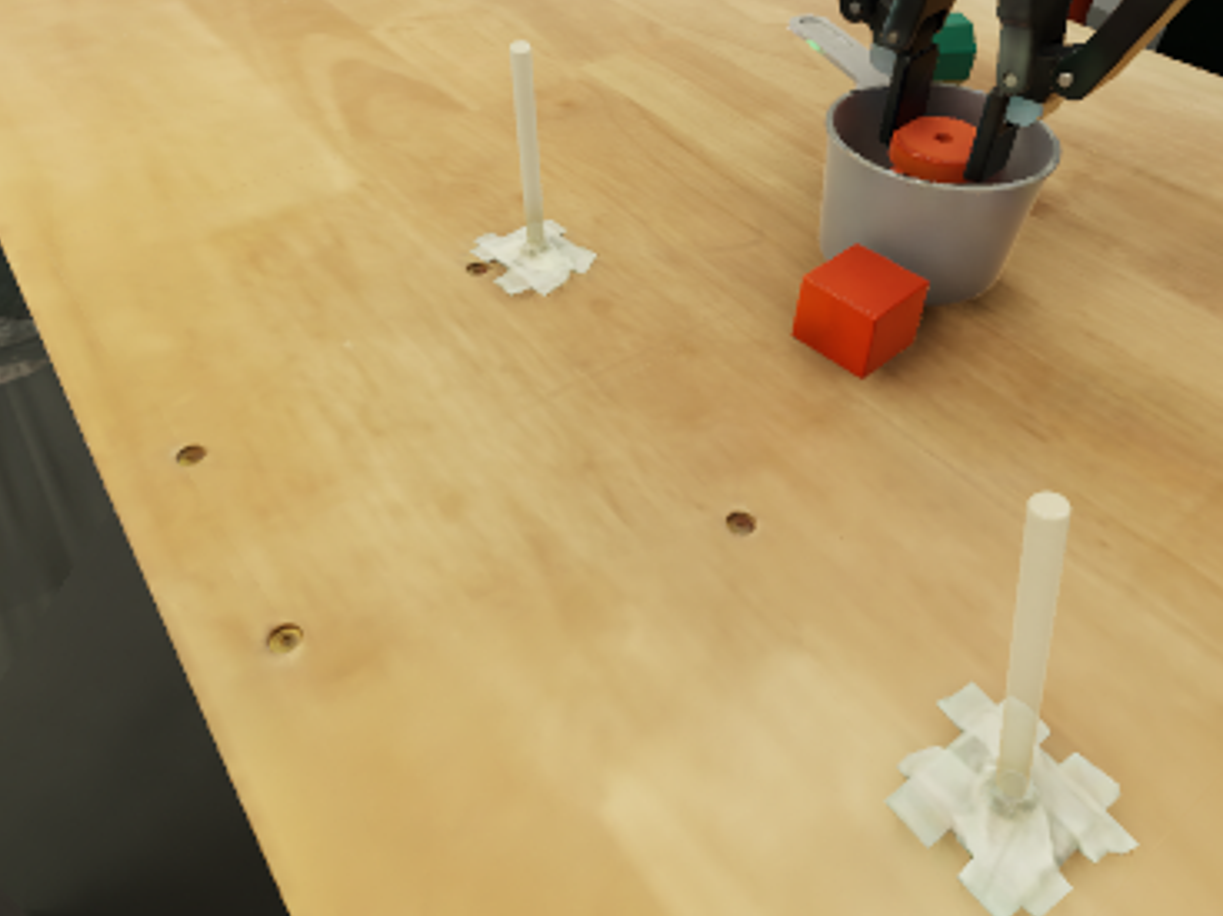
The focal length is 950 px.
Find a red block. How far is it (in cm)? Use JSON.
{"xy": [834, 321], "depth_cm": 33.6}
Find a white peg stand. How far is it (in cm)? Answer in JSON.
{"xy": [1028, 821], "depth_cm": 22.0}
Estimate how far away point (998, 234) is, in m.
0.348
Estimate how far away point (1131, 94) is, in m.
0.525
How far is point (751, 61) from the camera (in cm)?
54.6
